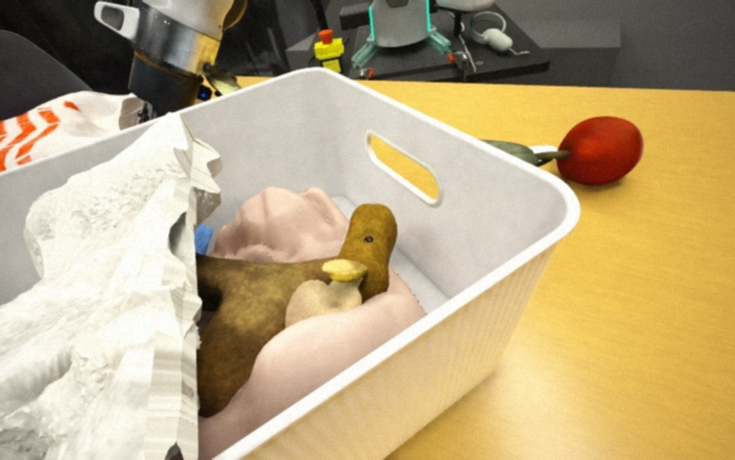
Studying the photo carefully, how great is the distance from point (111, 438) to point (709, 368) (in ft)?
1.105

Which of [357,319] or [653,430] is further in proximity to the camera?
[653,430]

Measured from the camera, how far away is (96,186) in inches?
7.00

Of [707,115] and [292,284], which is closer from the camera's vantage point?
[292,284]

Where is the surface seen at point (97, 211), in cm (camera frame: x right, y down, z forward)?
(-14.7, -1.0, 17.8)

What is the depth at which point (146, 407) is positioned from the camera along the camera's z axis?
0.084 metres

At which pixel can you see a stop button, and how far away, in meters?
(327, 49), 0.855 meters

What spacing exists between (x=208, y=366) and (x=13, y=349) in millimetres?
78

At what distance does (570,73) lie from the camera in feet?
4.953

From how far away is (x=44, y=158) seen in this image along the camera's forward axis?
26.2 centimetres

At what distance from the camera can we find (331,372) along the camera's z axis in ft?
0.481

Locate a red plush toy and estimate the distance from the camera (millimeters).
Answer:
[600,164], 333 millimeters

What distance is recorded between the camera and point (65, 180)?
0.275 meters

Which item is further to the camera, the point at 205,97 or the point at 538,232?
the point at 205,97

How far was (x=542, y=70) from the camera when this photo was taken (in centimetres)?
74.7

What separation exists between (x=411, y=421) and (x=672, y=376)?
0.623 feet

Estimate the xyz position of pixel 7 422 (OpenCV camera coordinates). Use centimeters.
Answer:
(-10.8, 5.7, 9.8)

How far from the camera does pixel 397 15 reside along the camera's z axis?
80.8 centimetres

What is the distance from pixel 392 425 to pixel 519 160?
15.3cm
